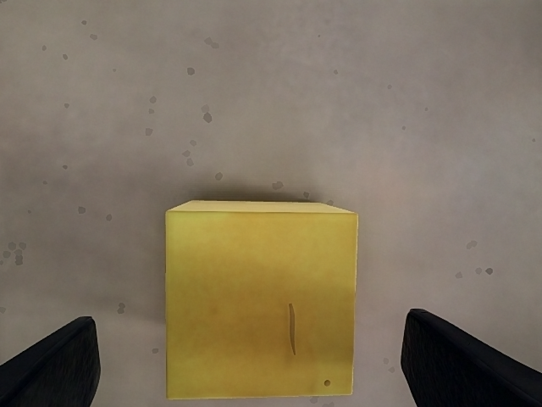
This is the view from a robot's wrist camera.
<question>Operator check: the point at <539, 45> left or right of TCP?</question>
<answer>Right.</answer>
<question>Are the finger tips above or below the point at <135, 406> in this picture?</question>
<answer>Above.</answer>
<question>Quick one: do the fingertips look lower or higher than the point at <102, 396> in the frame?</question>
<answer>Higher.</answer>
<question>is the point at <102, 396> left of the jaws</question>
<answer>Yes.</answer>
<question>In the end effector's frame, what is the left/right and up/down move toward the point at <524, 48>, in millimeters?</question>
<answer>Right: 132 mm, up: 96 mm.</answer>
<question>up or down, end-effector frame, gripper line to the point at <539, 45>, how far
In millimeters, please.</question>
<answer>Up: 97 mm.</answer>
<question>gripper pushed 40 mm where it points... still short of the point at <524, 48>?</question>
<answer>Yes.</answer>
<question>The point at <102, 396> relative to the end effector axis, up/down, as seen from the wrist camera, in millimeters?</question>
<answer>Down: 61 mm.</answer>
